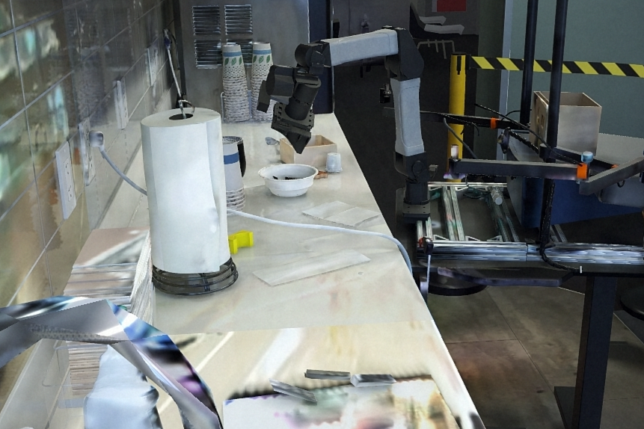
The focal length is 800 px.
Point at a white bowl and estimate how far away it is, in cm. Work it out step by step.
Pixel: (292, 189)
Edges: (264, 180), (312, 180)
Apparent size = 312 − 264 = 48 px
True size ≈ 12.3 cm
Depth = focal length × true size ÷ apparent size = 800 × 12.3 ÷ 48 = 205.0 cm
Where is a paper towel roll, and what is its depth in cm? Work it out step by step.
Pixel: (171, 164)
Edges: (146, 193), (225, 188)
Apparent size = √((225 − 146)² + (193 − 188)²) = 79 px
True size ≈ 14.4 cm
Depth = focal length × true size ÷ apparent size = 800 × 14.4 ÷ 79 = 145.8 cm
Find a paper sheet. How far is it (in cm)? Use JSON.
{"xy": [289, 275], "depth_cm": 157.2}
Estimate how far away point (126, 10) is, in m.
2.048
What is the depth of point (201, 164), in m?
1.415
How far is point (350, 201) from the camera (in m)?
2.017
